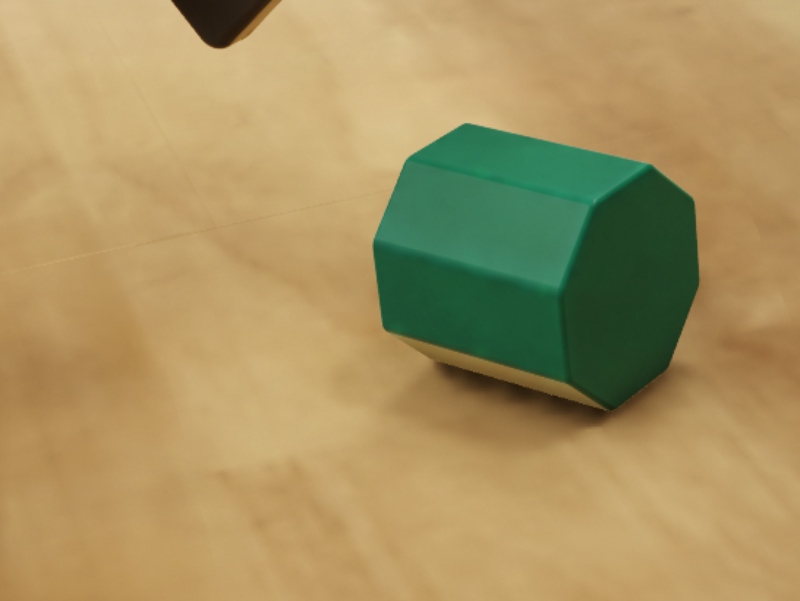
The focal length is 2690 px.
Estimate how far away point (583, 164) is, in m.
0.421
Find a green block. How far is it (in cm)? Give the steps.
Location: (548, 298)
Edge pixels: (383, 215), (691, 305)
Apparent size = √((691 − 383)² + (305 − 215)²) = 321 px
Actual size ≈ 5.2 cm
Depth = focal length × actual size ÷ apparent size = 2690 × 5.2 ÷ 321 = 43.6 cm
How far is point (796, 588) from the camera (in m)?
0.376
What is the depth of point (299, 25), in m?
0.594
